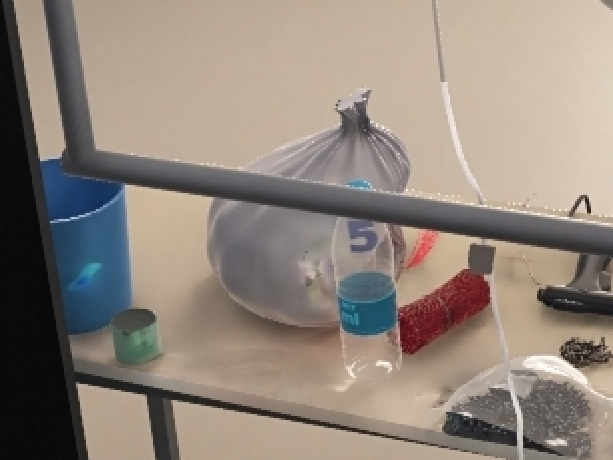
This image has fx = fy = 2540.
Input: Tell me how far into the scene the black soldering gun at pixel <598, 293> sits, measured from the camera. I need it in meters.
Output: ~2.82 m.
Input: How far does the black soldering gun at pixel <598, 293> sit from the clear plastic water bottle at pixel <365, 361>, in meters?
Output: ~0.28 m.
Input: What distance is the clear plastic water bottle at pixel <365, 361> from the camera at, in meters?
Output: ~2.73 m.
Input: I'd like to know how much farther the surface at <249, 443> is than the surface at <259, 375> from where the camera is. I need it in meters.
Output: ~1.20 m.
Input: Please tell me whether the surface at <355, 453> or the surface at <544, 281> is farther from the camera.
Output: The surface at <355, 453>.
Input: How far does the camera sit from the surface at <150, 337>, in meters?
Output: ~2.81 m.
